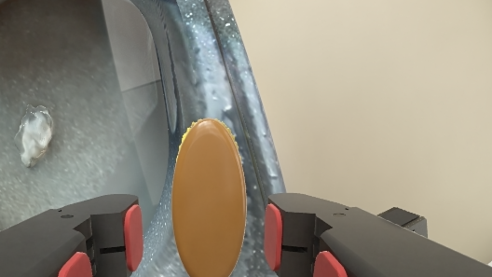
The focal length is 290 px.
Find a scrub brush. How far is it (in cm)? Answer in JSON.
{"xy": [203, 224], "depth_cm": 20.8}
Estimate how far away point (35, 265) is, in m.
0.06
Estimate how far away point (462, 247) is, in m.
1.12
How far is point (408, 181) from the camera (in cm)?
112.6
